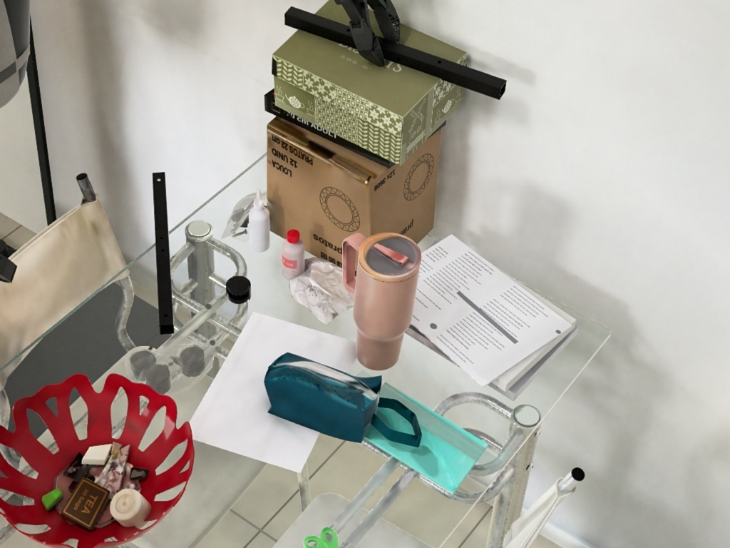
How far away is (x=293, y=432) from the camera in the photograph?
7.017 feet

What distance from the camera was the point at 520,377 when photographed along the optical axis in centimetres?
221.3

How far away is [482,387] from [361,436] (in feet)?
0.719

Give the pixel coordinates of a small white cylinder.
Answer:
[123, 504]

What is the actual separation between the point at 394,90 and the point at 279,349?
1.634ft

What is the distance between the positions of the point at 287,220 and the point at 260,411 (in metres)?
0.411

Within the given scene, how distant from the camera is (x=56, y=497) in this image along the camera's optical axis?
197.8 cm

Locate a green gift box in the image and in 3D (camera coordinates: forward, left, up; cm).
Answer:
(328,71), at (214.3, 6.0, 33.6)

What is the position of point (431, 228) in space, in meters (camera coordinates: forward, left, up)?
(2.481, -0.128, 0.087)

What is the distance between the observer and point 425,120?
2162mm

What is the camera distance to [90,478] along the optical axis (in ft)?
6.593

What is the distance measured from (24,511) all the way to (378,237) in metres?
0.697

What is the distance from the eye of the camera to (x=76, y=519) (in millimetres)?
1954

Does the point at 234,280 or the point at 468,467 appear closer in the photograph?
the point at 468,467

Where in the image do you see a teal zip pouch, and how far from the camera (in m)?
(312,407), 2.104 m

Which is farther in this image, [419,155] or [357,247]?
[419,155]

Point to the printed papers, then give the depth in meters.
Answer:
(520, 325), 2.243 meters

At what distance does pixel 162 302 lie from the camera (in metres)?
2.294

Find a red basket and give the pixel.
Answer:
(69, 437)

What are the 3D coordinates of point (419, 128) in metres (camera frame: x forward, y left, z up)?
(2.153, -0.091, 0.242)

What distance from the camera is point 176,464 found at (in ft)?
6.581
